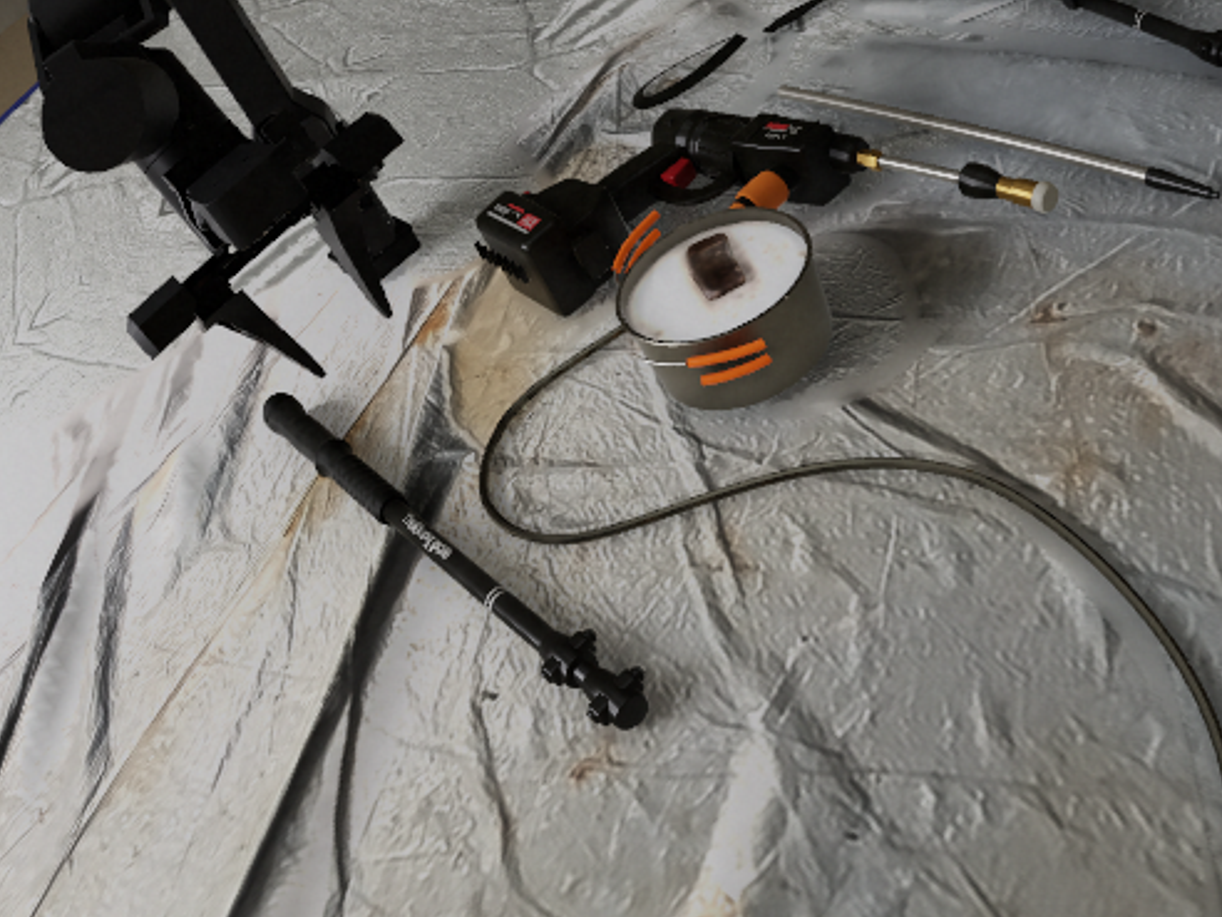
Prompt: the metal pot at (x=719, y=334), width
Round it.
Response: 13 cm wide.

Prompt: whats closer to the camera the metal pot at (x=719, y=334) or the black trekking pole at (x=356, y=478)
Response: The metal pot.

